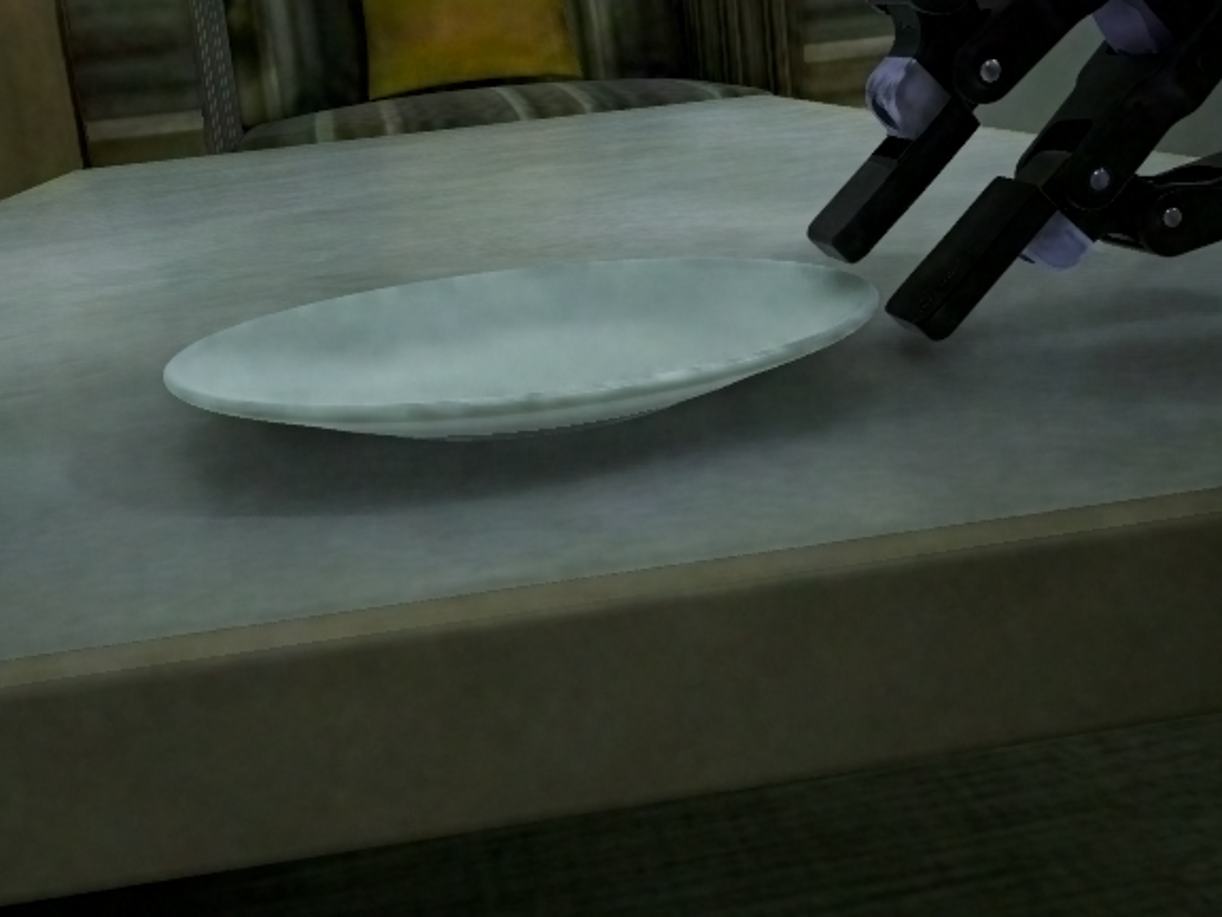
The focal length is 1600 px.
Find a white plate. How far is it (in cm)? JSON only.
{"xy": [484, 334], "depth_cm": 35.9}
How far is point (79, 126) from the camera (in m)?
1.62
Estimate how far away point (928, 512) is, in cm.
22.9
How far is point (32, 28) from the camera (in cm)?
157.7
